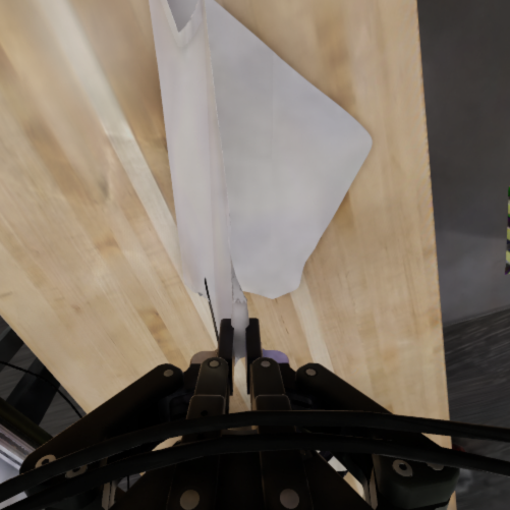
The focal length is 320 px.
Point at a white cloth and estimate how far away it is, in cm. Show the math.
Location: (287, 136)
Opposite edges: (166, 138), (349, 114)
Span in the image = √((349 - 166)² + (138 - 114)²) = 185 px
Actual span ≈ 19.5 cm
Depth = focal length × actual span / span in the image = 320 × 19.5 / 185 = 33.7 cm
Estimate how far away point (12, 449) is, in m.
0.519
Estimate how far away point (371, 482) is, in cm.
10.3
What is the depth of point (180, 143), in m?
0.295
